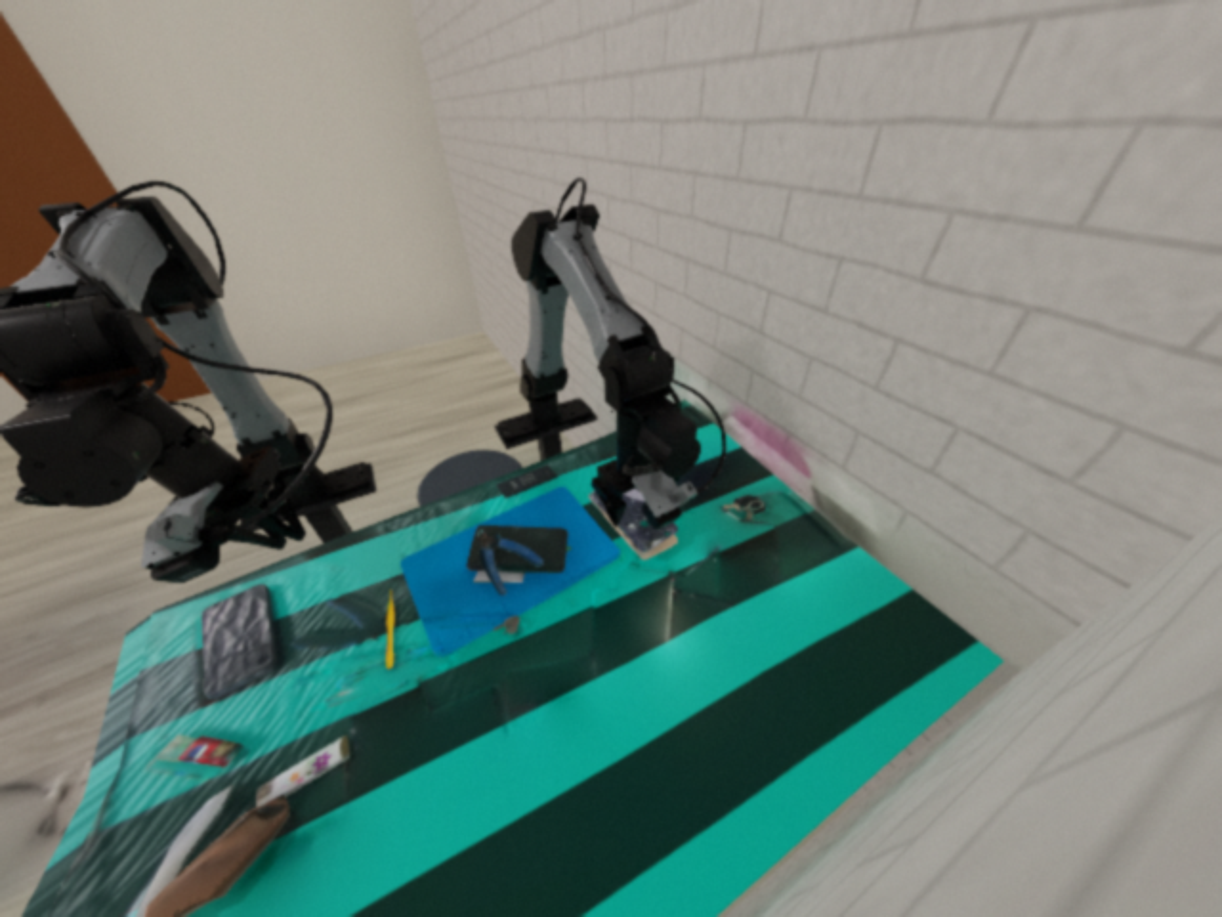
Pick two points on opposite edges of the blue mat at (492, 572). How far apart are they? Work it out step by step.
True size ≈ 28.9 cm
Edges: (418, 610), (595, 521)
Size in pixels = √((595 - 418)² + (610 - 521)²) = 198 px
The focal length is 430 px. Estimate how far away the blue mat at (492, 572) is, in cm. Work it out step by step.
Distance = focal length · true size / size in pixels = 430 · 28.9 / 198 = 62.8 cm
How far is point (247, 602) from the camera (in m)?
0.597
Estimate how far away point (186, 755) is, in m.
0.457
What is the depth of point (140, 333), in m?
0.352
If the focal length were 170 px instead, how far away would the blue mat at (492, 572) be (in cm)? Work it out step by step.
Distance = focal length · true size / size in pixels = 170 · 28.9 / 198 = 24.8 cm
